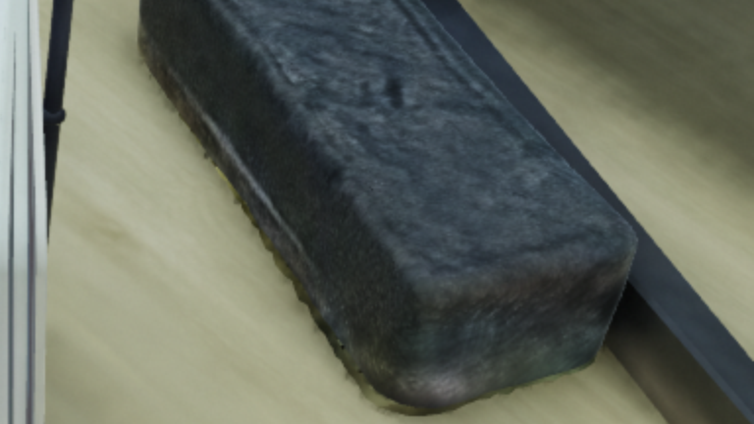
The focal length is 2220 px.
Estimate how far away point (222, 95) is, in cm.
45.0
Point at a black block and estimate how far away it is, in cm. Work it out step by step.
Pixel: (342, 165)
Opposite edges: (258, 229), (480, 70)
Size in pixels = √((480 - 258)² + (229 - 70)²) = 273 px
Actual size ≈ 5.5 cm
Distance = focal length × actual size / size in pixels = 2220 × 5.5 / 273 = 44.7 cm
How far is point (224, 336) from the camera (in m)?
0.422
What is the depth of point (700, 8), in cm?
52.8
